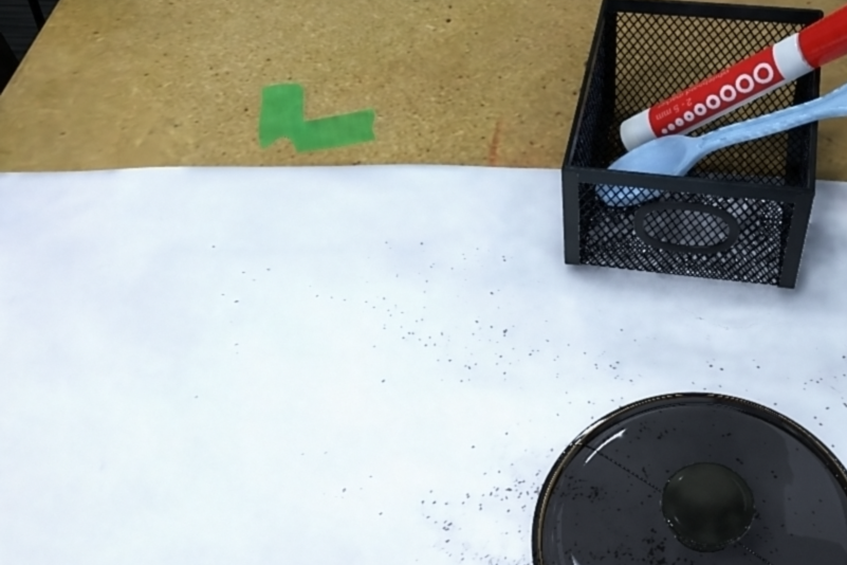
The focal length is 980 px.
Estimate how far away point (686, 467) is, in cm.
34.2
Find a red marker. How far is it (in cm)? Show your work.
Position in the image: (756, 72)
Edges: (623, 142), (802, 52)
Span in the image = sqrt((802 - 623)^2 + (142 - 52)^2) = 200 px
Physical span: about 9.1 cm
Distance = focal length * physical span / span in the image = 980 * 9.1 / 200 = 44.6 cm
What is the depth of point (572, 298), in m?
0.429
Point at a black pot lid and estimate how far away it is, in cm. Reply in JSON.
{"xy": [773, 553], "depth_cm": 33.7}
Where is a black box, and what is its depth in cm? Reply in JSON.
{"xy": [588, 159], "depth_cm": 46.0}
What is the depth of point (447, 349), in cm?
41.7
